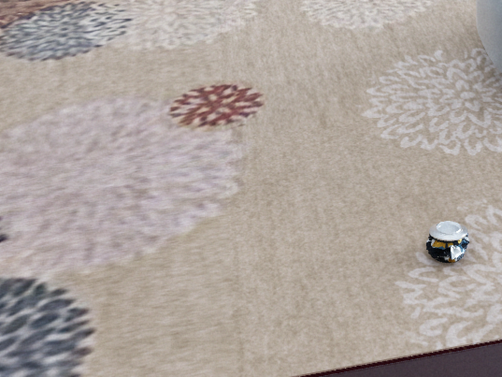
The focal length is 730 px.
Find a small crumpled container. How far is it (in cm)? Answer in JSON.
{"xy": [449, 248], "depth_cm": 118.4}
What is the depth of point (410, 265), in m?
1.209
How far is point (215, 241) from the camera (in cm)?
128.6
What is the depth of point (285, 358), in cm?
108.2
